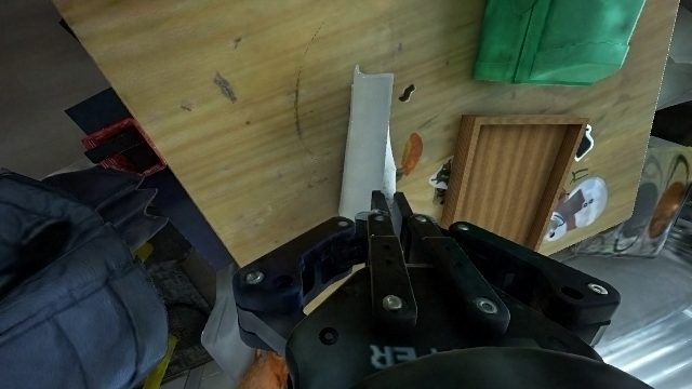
Check whether the distance from the camera to the wooden tray wall at (457, 174) is below 800 millimetres. Yes.
Which one's further back, the spot at (162, 233) or the spot at (414, 43)? The spot at (162, 233).
Does the spot at (275, 121) lie beyond 640 millimetres of the camera? No.
What distance separates the spot at (96, 118) from the camera? 663 millimetres.
Tell me how far into the scene the spot at (132, 52) sits, measured from the camera. 213 millimetres.
